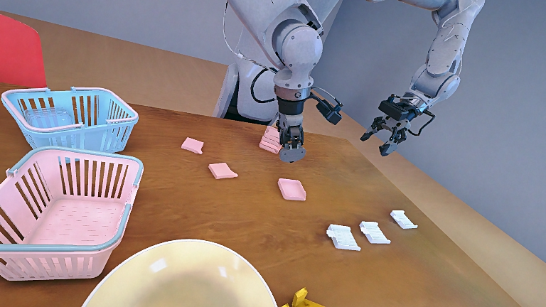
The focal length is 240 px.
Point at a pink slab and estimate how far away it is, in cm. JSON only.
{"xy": [196, 148], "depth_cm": 56.8}
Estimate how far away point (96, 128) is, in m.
0.392
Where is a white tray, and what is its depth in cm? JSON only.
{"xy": [340, 240], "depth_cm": 49.5}
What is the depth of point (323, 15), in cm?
66.8
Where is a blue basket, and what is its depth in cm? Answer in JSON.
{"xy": [98, 133], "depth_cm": 40.6}
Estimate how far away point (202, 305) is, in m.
0.275
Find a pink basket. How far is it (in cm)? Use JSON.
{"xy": [82, 239], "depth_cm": 31.6}
